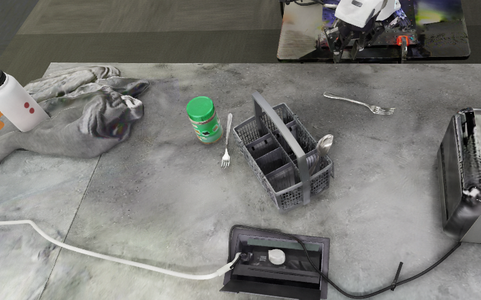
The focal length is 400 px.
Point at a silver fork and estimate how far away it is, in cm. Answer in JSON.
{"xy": [374, 109], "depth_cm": 108.8}
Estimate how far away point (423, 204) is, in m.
0.922
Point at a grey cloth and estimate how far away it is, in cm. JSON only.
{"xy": [87, 96], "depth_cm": 120.6}
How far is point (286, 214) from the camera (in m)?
0.966
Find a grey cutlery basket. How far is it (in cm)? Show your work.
Location: (273, 154)
Opposite edges: (253, 107), (313, 198)
Apparent size = √((313 - 253)² + (198 - 107)²) = 109 px
True size ≈ 26.3 cm
Distance from the camera = focal length × true size / apparent size = 400 × 26.3 / 109 = 96.5 cm
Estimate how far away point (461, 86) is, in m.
1.085
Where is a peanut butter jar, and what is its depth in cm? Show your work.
Location: (214, 132)
Opposite edges: (195, 132), (220, 123)
Apparent size = √((220 - 195)² + (132 - 123)²) = 27 px
True size ≈ 7.2 cm
Distance from the camera = focal length × true size / apparent size = 400 × 7.2 / 27 = 106.7 cm
